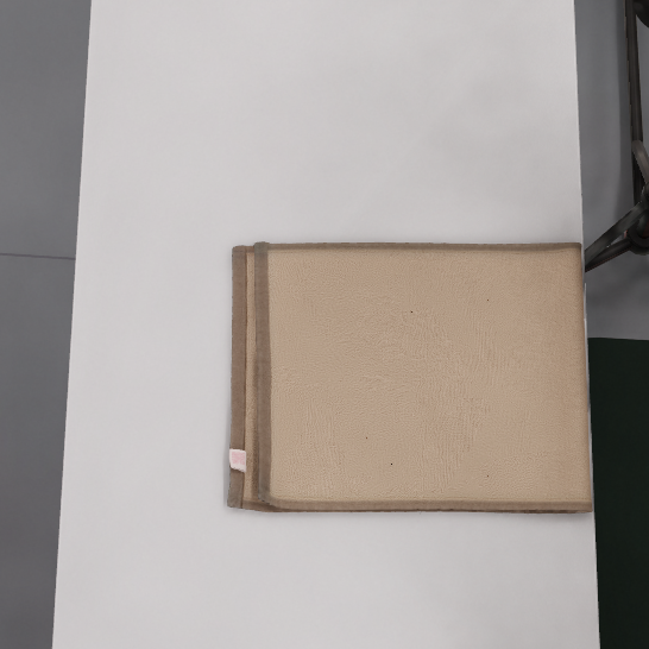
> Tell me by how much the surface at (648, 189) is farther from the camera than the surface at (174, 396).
~0.81 m.
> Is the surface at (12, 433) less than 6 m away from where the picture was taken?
Yes.
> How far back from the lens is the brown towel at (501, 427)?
~2.92 m.
